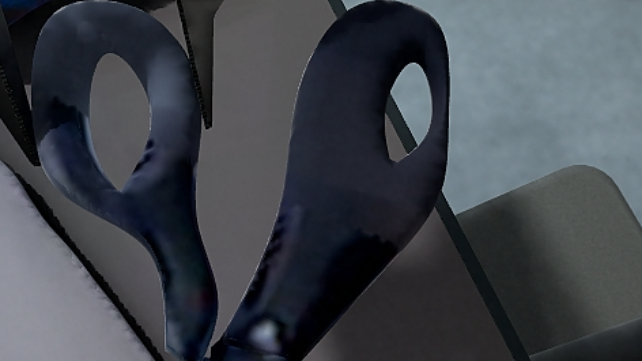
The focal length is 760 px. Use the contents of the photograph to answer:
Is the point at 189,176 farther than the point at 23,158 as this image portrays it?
No

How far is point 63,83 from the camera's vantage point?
19.3 centimetres

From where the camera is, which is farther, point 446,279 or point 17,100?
point 446,279

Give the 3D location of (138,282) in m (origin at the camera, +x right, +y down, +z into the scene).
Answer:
(-0.078, 0.043, 0.318)

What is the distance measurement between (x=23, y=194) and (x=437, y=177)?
7.68 inches

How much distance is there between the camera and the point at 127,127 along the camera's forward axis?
341 millimetres

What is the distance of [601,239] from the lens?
3.622 feet

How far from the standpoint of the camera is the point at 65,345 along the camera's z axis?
286 mm

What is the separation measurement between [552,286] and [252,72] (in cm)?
83.2

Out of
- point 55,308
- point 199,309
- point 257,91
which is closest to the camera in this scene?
point 199,309

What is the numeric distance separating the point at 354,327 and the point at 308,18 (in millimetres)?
147

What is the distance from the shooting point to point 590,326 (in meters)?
1.061

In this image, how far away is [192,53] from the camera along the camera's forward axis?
18.6cm

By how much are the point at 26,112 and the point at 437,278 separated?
0.632 feet

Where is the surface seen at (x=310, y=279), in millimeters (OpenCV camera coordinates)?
(-2, 24, 182)

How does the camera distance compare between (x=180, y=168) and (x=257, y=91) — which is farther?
(x=257, y=91)

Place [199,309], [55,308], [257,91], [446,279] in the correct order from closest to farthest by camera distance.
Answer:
[199,309] < [55,308] < [446,279] < [257,91]

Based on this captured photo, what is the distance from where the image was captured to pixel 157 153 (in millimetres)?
188

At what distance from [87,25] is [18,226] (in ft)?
0.435

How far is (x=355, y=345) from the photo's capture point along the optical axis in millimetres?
314

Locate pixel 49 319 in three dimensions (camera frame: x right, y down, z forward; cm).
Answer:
(-10.6, 5.4, 28.9)

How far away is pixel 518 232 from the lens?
110.1 centimetres

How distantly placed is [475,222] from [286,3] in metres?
0.789
